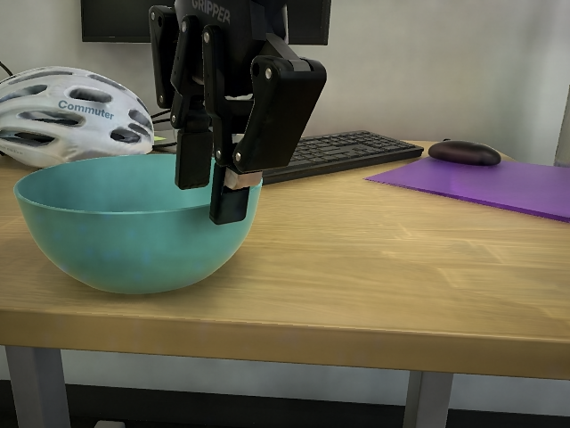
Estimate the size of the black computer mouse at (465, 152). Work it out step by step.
Physical size ≈ 10.7 cm
Edges: (429, 147), (501, 157)
Size in pixels = √((501 - 429)² + (157 - 147)²) = 73 px
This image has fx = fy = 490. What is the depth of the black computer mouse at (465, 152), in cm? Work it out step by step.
Distance from the camera = focal length × physical size / size in pixels = 490 × 10.7 / 73 = 71.8 cm
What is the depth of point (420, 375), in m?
0.773
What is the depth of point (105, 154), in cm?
67.9
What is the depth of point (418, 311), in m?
0.317
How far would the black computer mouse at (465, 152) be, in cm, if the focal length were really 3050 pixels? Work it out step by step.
Distance from the camera = focal length × physical size / size in pixels = 3050 × 10.7 / 73 = 447.1 cm
